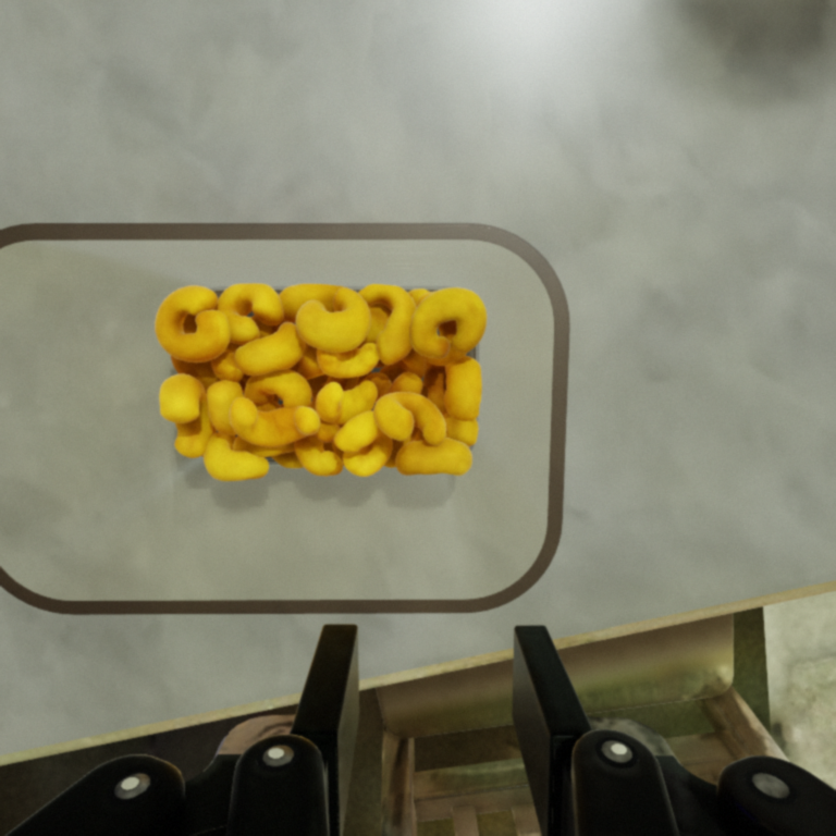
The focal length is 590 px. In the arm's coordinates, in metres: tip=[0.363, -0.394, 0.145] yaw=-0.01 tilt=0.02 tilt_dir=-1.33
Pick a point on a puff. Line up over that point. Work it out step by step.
Puff: pixel (302, 418)
Spot straight below the gripper: (429, 536)
Offset right in the picture ≈ -0.053 m
Offset up in the picture ≈ 0.033 m
Picture right, in the arm's axes = (cos(yaw), sin(yaw)) = (cos(-0.01), sin(-0.01)) = (1.000, -0.010)
Picture up, in the arm's axes = (-sin(yaw), cos(yaw)) = (0.010, 1.000)
Move = offset right * picture right + offset up * picture up = -0.053 * (1.000, -0.010) + 0.033 * (0.010, 1.000) = (-0.053, 0.034) m
Goal = tip + move = (0.363, -0.394) + (-0.053, 0.034) = (0.310, -0.360) m
Distance to move = sqrt((-0.053)^2 + 0.034^2) = 0.063 m
Lined up already (within 0.02 m)? 0.063 >= 0.02, so no
